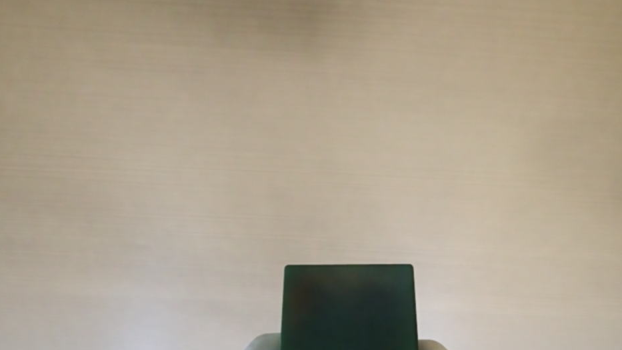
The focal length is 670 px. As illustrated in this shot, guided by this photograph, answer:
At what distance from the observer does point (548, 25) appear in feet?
0.43

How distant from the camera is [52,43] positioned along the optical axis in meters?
0.14

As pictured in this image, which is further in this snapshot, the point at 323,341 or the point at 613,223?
the point at 613,223

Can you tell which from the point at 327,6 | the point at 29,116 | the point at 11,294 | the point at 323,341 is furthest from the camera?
the point at 11,294

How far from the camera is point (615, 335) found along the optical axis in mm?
268

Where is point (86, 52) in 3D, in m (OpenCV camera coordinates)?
(-0.047, -0.026, 0.140)

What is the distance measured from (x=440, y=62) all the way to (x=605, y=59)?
3.4cm

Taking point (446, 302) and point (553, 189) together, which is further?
point (446, 302)

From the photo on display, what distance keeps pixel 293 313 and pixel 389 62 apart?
0.06 m

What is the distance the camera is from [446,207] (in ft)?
0.62

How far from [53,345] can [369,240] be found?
0.534 feet

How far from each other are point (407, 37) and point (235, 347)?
0.19 metres

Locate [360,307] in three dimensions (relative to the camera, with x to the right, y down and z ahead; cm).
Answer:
(0.7, 2.0, 10.0)

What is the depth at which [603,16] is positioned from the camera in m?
0.13

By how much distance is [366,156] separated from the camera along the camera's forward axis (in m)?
0.17

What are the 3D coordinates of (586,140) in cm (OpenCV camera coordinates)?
(6.7, -0.8, 16.2)

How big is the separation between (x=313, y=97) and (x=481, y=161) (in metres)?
0.05

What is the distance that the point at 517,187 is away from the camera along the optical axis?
0.18 meters

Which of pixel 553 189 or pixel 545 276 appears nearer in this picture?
pixel 553 189

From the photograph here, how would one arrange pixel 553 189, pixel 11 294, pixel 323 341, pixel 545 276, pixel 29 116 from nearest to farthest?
pixel 323 341, pixel 29 116, pixel 553 189, pixel 545 276, pixel 11 294

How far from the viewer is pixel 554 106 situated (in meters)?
0.15

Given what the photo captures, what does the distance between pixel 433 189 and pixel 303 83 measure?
5.5 cm

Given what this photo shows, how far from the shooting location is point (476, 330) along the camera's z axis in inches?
10.48
